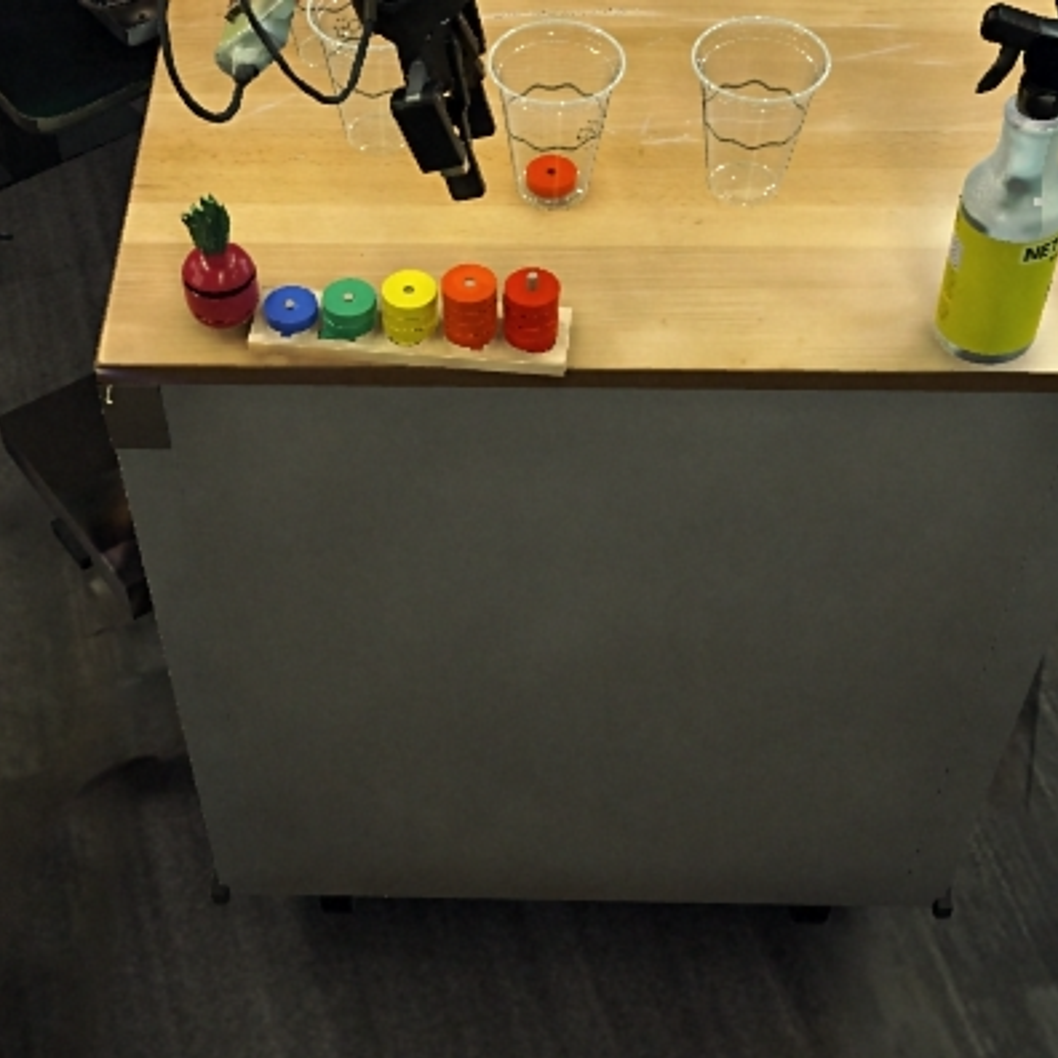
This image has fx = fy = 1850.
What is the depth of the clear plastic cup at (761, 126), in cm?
125.3
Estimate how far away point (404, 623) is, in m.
1.48
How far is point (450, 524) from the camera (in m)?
1.38
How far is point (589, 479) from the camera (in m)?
1.33
